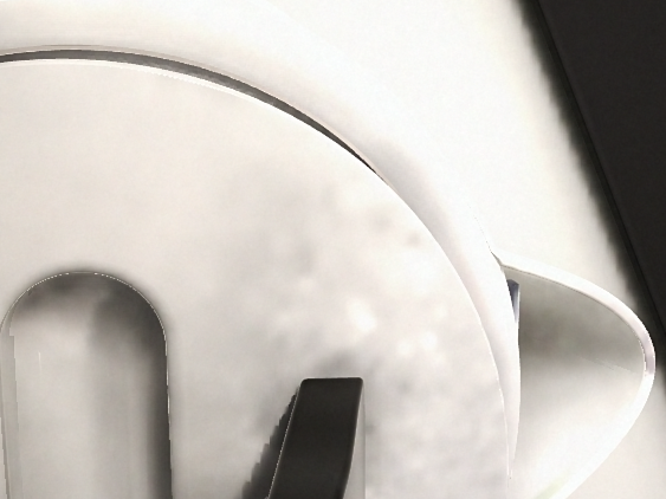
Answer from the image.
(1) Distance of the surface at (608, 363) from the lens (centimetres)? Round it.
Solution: about 20 cm
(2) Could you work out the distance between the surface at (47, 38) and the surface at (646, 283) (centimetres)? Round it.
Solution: about 24 cm
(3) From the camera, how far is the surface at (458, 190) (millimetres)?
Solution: about 172 mm
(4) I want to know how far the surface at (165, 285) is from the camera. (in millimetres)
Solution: about 148 mm
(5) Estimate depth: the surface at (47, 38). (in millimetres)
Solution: about 153 mm
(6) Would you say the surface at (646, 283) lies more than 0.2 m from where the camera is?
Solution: yes
